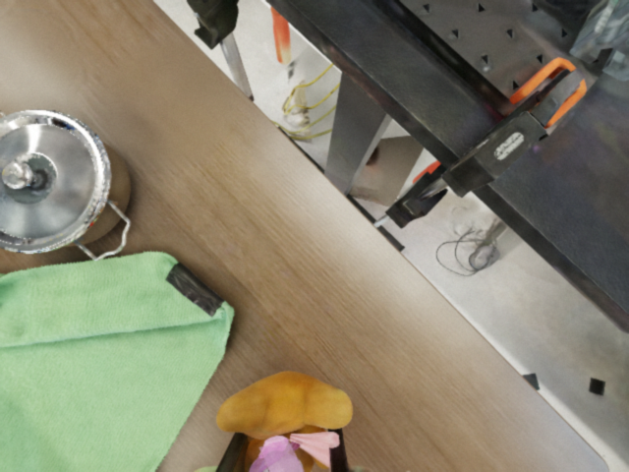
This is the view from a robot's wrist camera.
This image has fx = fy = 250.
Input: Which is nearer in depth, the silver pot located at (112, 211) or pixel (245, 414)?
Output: Pixel (245, 414)
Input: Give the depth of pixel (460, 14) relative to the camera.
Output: 16.3 centimetres
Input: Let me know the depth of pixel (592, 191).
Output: 16.6 centimetres
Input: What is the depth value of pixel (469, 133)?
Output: 16.8 centimetres
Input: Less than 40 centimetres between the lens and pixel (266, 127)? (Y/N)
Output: Y
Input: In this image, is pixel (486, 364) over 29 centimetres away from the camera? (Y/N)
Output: N
